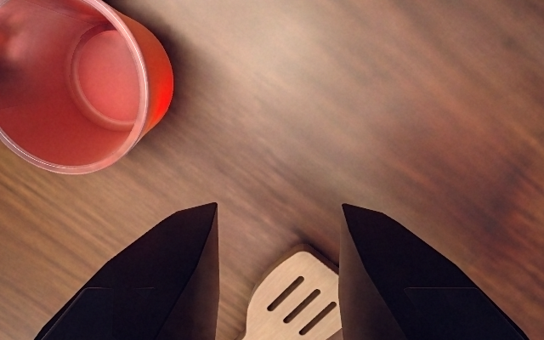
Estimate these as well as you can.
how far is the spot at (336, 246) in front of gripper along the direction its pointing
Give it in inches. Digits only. 2.8
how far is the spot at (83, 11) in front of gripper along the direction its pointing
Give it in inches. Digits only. 2.3
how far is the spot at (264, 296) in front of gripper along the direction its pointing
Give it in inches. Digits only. 2.6
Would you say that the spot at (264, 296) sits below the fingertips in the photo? yes
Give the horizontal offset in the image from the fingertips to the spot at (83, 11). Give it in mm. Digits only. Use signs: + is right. -67
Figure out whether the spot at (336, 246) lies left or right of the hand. right
